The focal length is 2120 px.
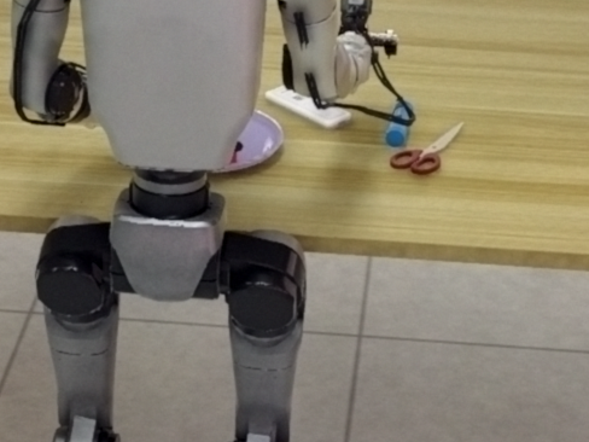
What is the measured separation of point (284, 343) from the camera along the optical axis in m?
2.613

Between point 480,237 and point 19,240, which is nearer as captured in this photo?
point 480,237

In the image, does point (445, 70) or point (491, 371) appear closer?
point (445, 70)

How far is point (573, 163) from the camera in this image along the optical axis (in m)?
2.808

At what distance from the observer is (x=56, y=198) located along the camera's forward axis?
2681mm

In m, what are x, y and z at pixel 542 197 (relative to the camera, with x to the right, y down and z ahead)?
(0.318, -0.030, 2.719)

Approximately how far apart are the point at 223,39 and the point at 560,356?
157.6 centimetres

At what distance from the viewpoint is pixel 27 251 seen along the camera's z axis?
4.042 metres

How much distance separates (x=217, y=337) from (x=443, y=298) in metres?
0.442

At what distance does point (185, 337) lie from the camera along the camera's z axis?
12.396ft

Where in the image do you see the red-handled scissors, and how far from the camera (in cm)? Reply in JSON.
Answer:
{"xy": [413, 164], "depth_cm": 277.3}

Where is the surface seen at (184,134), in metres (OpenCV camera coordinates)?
(-0.126, -0.098, 2.405)

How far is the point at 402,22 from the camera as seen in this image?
3223 mm

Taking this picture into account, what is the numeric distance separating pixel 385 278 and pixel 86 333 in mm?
1429

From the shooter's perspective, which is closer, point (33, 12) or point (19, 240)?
point (33, 12)

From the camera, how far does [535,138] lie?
2874 mm

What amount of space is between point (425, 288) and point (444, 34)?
873 mm

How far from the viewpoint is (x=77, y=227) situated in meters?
2.545
